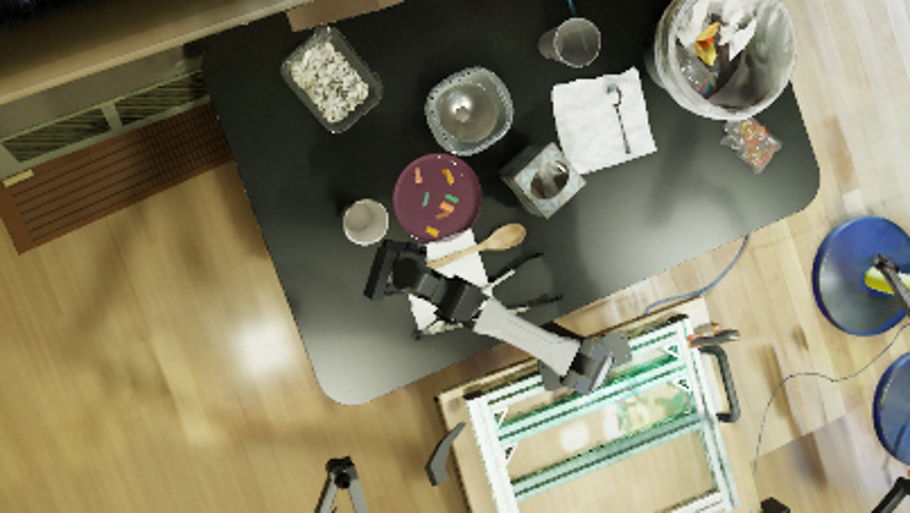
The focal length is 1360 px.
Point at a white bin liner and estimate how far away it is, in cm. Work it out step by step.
Pixel: (777, 55)
Edge pixels: (655, 47), (796, 47)
Size in the image = 796 - 655 = 141 px
True size ~ 29.0 cm
Distance = focal length * true size / size in the image = 1360 * 29.0 / 141 = 279.7 cm
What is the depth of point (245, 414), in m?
3.416
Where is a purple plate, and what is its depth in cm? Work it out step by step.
Pixel: (412, 190)
Edge pixels: (436, 153), (436, 243)
Size in the image = 243 - 153 = 90 px
True size ~ 18.5 cm
Distance = focal length * true size / size in the image = 1360 * 18.5 / 90 = 279.6 cm
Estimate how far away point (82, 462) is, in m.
3.298
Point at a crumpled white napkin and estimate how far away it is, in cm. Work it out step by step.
Pixel: (572, 105)
Edge pixels: (558, 131), (645, 111)
Size in the image = sqrt((645 - 558)**2 + (131 - 111)**2) = 89 px
True size ~ 20.1 cm
Distance = focal length * true size / size in the image = 1360 * 20.1 / 89 = 307.1 cm
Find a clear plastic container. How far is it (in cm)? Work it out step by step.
Pixel: (328, 32)
Edge pixels: (300, 43), (363, 115)
Size in the image = sqrt((363 - 300)**2 + (115 - 43)**2) = 96 px
True size ~ 18.8 cm
Distance = focal length * true size / size in the image = 1360 * 18.8 / 96 = 266.3 cm
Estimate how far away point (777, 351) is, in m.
3.872
